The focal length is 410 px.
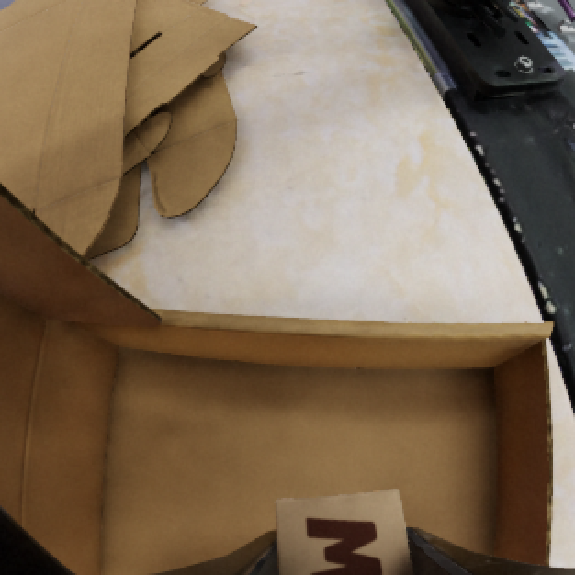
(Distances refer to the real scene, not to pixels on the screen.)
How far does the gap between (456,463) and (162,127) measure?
241mm

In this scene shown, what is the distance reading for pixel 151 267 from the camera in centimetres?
21.2

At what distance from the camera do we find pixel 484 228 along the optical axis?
0.197 metres

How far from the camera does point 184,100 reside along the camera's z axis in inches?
9.64

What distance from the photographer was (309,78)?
24.7 cm

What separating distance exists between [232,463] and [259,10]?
321 millimetres

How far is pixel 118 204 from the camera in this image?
224mm

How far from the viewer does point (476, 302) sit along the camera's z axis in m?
0.185

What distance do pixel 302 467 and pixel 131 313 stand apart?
104 mm

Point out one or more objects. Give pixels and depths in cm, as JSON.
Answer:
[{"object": "flat brown cardboard sheet", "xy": [202, 46], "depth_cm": 24.0}]

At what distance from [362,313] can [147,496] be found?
0.134 metres

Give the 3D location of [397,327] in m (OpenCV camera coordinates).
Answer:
(0.033, 0.013, 0.123)

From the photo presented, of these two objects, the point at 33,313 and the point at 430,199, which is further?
the point at 430,199

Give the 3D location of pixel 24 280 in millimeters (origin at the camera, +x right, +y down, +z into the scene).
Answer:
(-69, 0, 94)

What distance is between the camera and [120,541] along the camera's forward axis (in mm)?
163

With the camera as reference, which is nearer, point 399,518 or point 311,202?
point 399,518

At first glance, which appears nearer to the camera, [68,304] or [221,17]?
[68,304]

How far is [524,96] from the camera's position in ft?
0.715
